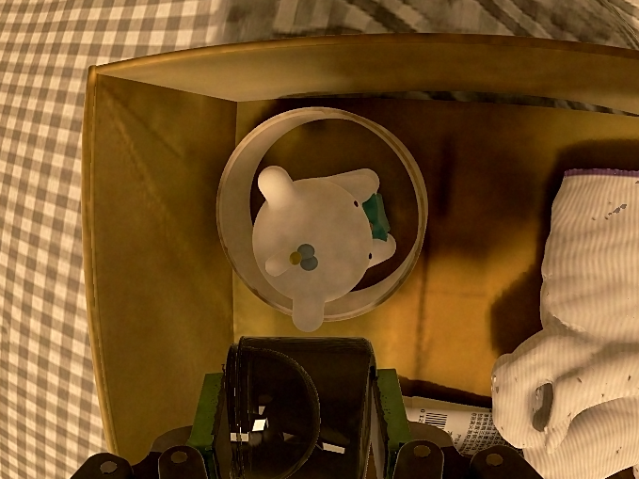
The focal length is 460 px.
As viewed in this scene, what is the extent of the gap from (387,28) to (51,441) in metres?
0.366

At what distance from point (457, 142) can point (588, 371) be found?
10.3 centimetres

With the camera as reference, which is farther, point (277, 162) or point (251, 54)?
point (277, 162)

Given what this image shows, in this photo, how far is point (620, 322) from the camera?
143mm

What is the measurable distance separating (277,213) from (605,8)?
202 millimetres

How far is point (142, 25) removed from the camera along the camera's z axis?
0.801 ft

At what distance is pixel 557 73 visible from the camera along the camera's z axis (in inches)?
4.46

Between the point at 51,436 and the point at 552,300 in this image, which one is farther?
the point at 51,436

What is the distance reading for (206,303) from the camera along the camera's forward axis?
19.8cm

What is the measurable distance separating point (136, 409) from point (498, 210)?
16.2 cm

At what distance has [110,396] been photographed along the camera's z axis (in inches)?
5.34

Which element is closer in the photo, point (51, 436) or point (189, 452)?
point (189, 452)

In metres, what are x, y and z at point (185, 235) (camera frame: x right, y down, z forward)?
(-0.052, -0.001, 0.176)

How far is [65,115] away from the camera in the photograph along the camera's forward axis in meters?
0.270

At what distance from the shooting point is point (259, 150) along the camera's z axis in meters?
0.194

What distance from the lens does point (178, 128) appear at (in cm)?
15.9

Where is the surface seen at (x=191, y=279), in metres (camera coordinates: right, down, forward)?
(-0.052, 0.017, 0.184)
